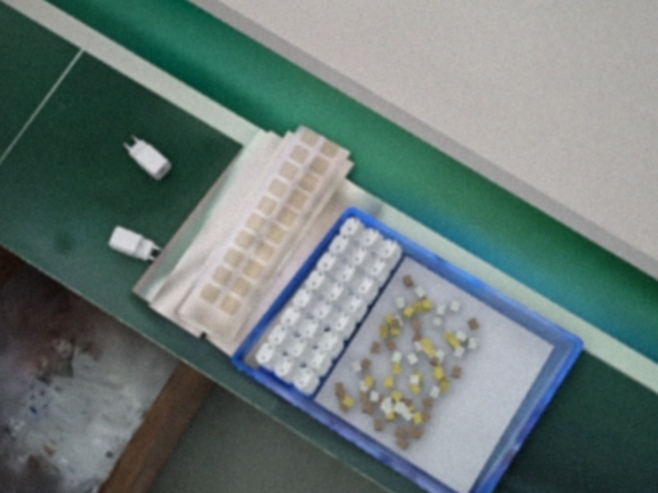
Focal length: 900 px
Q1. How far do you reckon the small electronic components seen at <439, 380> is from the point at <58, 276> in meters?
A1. 0.63 m

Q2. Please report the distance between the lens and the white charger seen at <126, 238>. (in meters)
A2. 1.44 m

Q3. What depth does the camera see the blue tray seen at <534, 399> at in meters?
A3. 1.39 m

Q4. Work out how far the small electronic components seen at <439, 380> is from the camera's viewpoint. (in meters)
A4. 1.38 m

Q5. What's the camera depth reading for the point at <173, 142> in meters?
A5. 1.52 m

